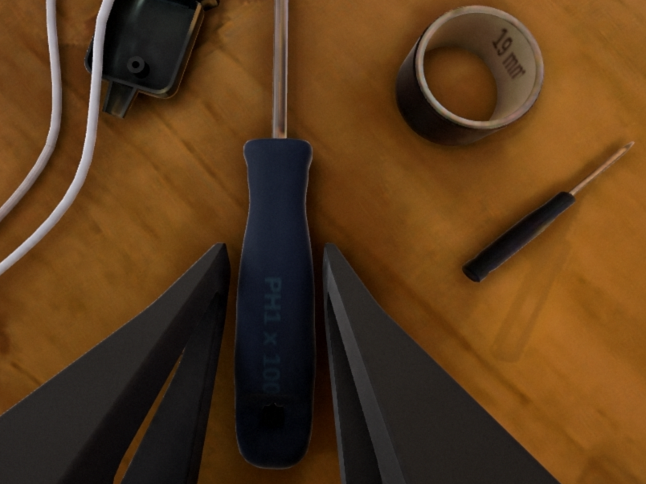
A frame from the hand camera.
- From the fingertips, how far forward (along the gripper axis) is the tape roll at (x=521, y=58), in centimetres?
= 4.2
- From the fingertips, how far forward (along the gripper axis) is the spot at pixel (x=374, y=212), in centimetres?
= 1.7
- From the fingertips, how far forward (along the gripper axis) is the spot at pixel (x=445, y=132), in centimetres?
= 2.6
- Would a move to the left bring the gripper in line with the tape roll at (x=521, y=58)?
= no
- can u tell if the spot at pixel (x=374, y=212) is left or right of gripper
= right
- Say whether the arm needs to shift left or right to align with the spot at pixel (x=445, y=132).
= right
